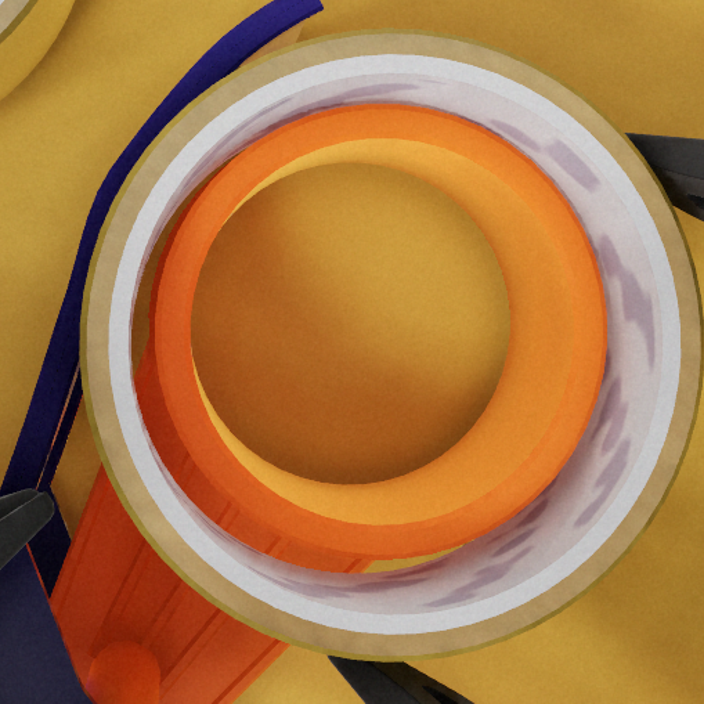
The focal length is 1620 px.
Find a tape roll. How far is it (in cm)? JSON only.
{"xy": [540, 551], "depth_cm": 24.1}
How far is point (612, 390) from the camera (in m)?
0.26
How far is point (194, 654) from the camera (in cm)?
29.7
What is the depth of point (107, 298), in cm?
22.4
